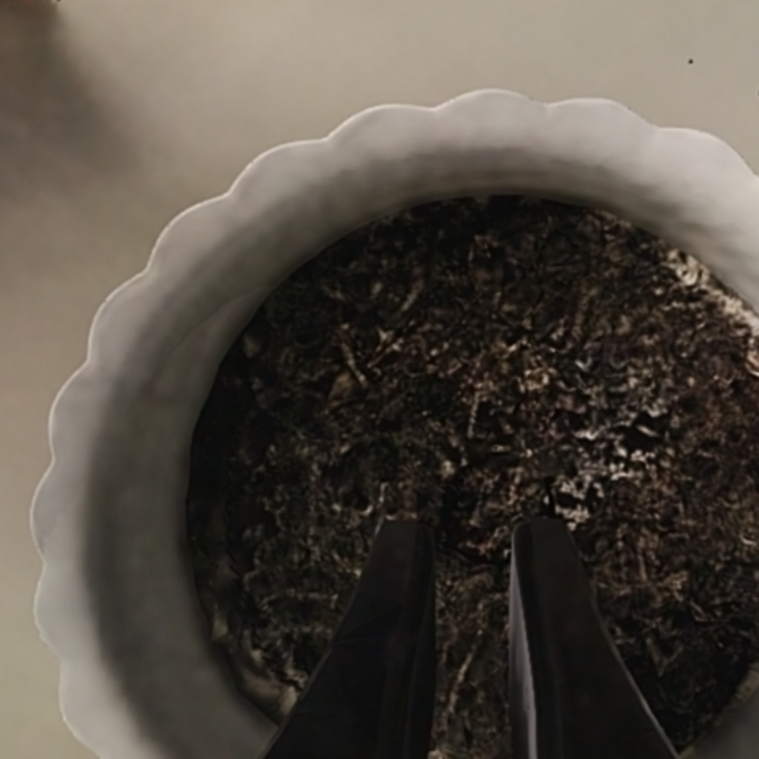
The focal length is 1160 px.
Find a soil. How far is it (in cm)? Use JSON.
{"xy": [607, 344], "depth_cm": 18.0}
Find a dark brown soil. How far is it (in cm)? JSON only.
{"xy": [403, 233], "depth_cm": 17.8}
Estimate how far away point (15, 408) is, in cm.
23.6
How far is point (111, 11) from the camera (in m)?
0.223
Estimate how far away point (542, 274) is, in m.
0.178
